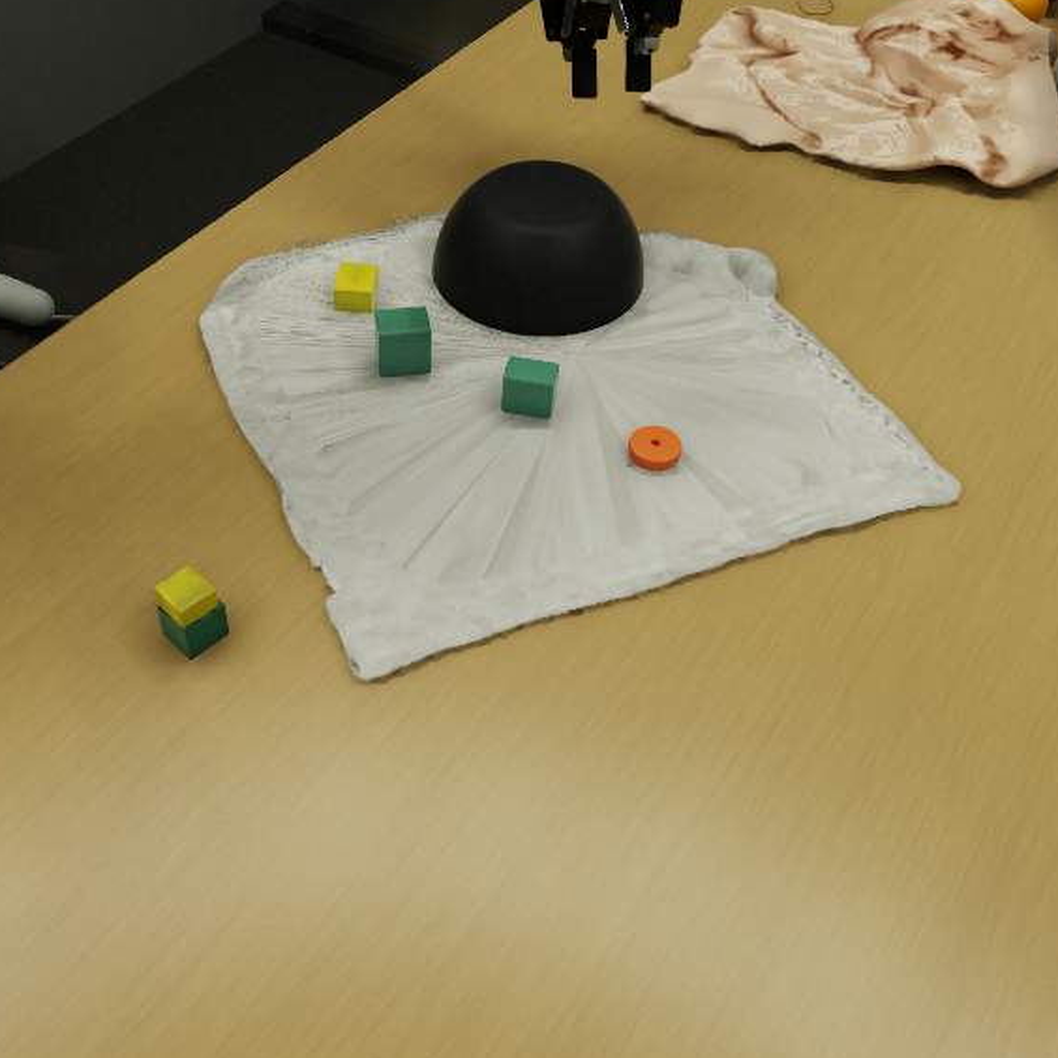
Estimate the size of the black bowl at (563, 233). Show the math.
Actual span: about 15.7 cm
Edge pixels: (439, 235), (643, 261)
Apparent span = sqrt((643 - 439)^2 + (261 - 235)^2) = 206 px
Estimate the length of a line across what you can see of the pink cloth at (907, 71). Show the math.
Actual span: about 33.2 cm
Edge pixels: (700, 41), (1057, 94)
Apparent span = sqrt((1057 - 700)^2 + (94 - 41)^2) = 361 px
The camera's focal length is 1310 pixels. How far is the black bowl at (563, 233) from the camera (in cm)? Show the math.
Distance = focal length * actual span / apparent span = 1310 * 15.7 / 206 = 99.8 cm
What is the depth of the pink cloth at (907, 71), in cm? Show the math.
Distance = focal length * actual span / apparent span = 1310 * 33.2 / 361 = 120.5 cm
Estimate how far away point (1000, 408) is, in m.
0.94
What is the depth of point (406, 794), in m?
0.71
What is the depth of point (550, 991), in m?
0.64
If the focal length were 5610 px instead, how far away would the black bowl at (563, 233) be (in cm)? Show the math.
Distance = focal length * actual span / apparent span = 5610 * 15.7 / 206 = 427.6 cm
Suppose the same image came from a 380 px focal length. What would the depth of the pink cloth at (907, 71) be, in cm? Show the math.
Distance = focal length * actual span / apparent span = 380 * 33.2 / 361 = 34.9 cm
